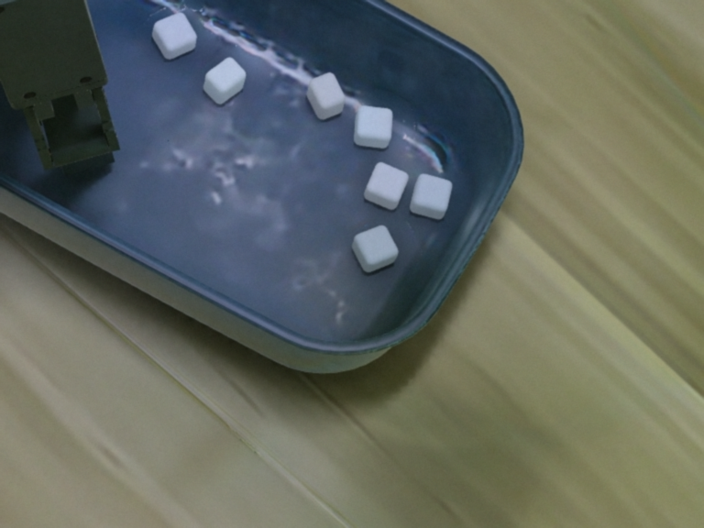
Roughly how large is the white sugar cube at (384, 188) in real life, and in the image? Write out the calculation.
Actual size ≈ 1.8 cm
Edges: (378, 204), (394, 167)
Size in the image = sqrt((394 - 378)^2 + (204 - 167)^2) = 40 px
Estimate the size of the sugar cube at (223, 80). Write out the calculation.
Actual size ≈ 2.0 cm
Edges: (207, 93), (241, 67)
Size in the image = sqrt((241 - 207)^2 + (93 - 67)^2) = 43 px
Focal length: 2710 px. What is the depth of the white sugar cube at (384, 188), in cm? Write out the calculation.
Depth = focal length * actual size / size in the image = 2710 * 1.8 / 40 = 122.0 cm
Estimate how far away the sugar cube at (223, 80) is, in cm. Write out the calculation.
Depth = focal length * actual size / size in the image = 2710 * 2.0 / 43 = 126.0 cm
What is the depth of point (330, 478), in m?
1.19
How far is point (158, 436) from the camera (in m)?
1.18
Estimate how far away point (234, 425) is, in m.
1.19
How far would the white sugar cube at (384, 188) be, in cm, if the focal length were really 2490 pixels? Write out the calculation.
Depth = focal length * actual size / size in the image = 2490 * 1.8 / 40 = 112.0 cm
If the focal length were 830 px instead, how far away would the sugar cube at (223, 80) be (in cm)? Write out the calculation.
Depth = focal length * actual size / size in the image = 830 * 2.0 / 43 = 38.6 cm
